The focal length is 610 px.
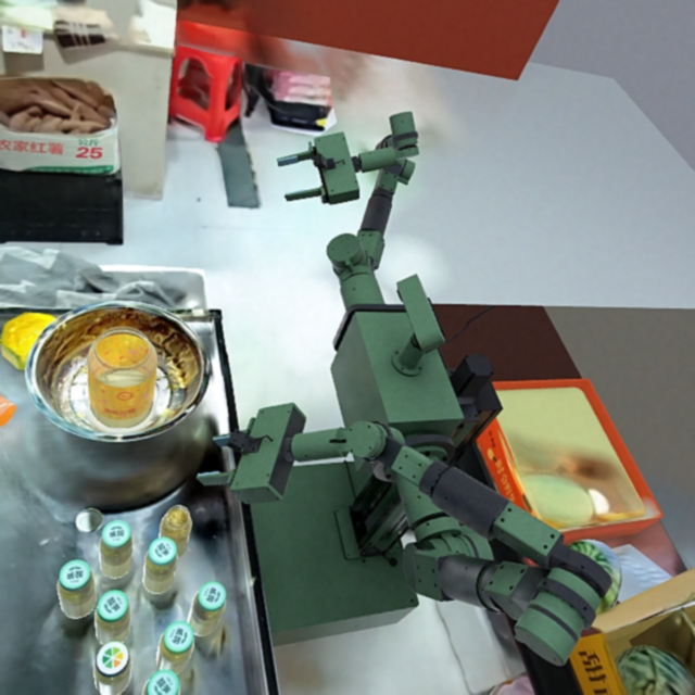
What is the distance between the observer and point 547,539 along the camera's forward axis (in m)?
0.746

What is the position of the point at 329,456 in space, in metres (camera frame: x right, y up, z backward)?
(-0.026, -0.160, -0.898)

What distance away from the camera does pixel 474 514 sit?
78.6 cm

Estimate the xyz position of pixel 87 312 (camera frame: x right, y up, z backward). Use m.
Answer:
(-0.636, 0.086, -1.498)

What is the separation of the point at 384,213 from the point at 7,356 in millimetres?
1002

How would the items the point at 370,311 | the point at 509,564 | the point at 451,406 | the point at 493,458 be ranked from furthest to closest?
the point at 493,458, the point at 370,311, the point at 451,406, the point at 509,564

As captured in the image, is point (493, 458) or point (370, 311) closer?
point (370, 311)

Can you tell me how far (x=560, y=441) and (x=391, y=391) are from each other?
750 mm

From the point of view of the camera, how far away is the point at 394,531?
6.398 ft

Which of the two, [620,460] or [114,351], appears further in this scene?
[620,460]

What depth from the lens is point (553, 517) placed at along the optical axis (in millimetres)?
1536

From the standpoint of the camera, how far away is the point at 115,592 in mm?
1082

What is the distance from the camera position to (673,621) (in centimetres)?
135.6

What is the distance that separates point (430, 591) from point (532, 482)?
711 mm

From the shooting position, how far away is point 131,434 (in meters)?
1.328

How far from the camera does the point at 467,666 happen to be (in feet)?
6.603

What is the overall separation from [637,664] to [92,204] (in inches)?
98.38
